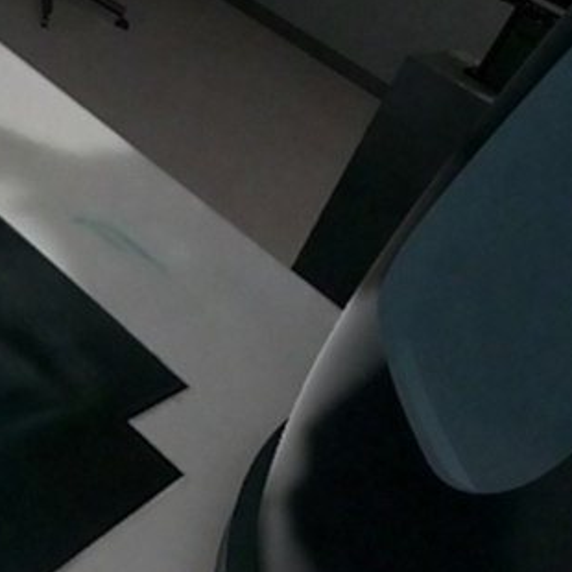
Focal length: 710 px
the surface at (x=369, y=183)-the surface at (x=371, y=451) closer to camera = surface at (x=371, y=451)
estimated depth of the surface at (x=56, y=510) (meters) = 0.137
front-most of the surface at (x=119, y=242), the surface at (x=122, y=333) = surface at (x=122, y=333)
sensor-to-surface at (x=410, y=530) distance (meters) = 0.083
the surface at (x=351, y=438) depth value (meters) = 0.098
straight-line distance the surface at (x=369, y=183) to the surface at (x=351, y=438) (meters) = 0.581
